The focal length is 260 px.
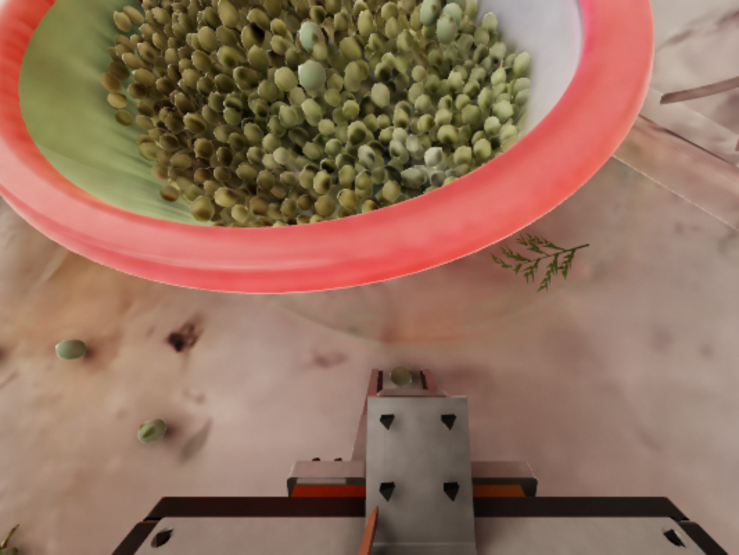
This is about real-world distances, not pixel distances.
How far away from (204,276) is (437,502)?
0.324 feet

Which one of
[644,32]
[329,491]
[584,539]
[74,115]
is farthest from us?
[74,115]

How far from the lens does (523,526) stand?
0.218ft

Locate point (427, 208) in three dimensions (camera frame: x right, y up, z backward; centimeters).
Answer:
(2.2, 2.5, -9.3)

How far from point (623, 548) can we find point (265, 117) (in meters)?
0.24

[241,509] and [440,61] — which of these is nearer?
[241,509]

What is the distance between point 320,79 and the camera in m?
0.15

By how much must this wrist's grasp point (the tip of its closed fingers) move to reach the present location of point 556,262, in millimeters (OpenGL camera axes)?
(135, 79, -33)

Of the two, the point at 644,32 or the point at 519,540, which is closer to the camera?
the point at 519,540

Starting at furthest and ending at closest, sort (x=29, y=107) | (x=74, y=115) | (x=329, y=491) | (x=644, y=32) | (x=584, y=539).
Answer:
(x=74, y=115) > (x=29, y=107) > (x=644, y=32) > (x=329, y=491) > (x=584, y=539)

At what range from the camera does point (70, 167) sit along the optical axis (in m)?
0.14

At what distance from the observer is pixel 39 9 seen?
17.7 centimetres

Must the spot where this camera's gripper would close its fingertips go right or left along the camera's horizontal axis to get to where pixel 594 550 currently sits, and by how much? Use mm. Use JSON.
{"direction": "right", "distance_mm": 34}

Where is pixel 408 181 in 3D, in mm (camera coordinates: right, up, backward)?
(26, 60, -158)

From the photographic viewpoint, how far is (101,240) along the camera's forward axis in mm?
101

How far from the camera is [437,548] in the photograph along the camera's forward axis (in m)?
0.06

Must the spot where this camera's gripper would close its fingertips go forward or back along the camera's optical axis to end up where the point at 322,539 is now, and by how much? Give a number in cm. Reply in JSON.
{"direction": "back", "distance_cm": 10.1}

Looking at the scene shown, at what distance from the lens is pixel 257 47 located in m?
0.16

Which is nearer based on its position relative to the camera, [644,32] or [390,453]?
[390,453]

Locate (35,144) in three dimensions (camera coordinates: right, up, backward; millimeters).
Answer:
(-155, 63, -136)

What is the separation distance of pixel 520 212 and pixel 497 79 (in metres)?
0.16

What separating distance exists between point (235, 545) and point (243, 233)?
0.294 feet

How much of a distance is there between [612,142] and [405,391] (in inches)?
5.08

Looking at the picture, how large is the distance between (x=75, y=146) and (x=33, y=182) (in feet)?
0.21

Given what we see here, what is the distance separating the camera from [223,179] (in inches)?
6.68

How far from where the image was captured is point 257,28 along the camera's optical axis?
0.16 m

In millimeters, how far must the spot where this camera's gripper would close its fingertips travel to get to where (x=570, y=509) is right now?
107
